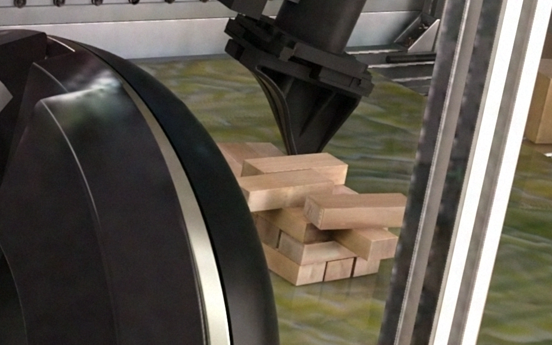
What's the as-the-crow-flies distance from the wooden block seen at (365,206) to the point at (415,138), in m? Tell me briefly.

Best guess: 0.4 m.

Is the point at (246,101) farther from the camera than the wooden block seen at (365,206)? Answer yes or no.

yes

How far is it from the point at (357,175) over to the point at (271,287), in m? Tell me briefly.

Approximately 0.8 m.

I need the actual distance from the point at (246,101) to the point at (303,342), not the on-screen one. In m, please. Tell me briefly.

Close to 0.5 m.

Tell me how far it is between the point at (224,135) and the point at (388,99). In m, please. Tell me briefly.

That's roughly 0.2 m.

